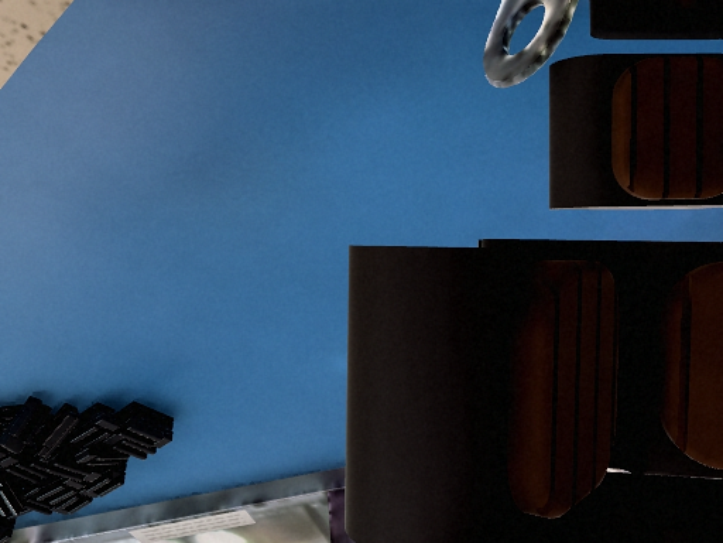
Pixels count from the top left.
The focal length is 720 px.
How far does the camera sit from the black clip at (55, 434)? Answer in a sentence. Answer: It's about 0.245 m away.
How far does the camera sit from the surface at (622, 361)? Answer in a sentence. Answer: It's about 0.066 m away.
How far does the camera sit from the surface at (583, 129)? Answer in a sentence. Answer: It's about 0.092 m away.
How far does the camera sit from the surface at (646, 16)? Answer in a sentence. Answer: It's about 0.096 m away.
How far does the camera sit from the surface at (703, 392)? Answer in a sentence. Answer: It's about 0.060 m away.
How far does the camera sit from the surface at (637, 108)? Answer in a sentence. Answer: It's about 0.089 m away.
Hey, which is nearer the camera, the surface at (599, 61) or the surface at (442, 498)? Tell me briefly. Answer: The surface at (442, 498), it seems.
